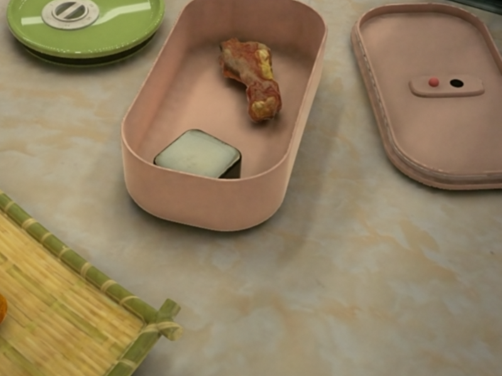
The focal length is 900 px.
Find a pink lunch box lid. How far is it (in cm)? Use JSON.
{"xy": [432, 56], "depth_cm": 63.7}
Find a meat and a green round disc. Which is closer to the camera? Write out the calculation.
Meat: pixel (266, 102), depth ~ 57.5 cm
Green round disc: pixel (47, 5), depth ~ 67.3 cm
Comparison: 57.5 < 67.3
Closer to the camera: meat
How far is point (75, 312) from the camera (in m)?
0.465
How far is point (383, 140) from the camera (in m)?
0.572
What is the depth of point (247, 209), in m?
0.506
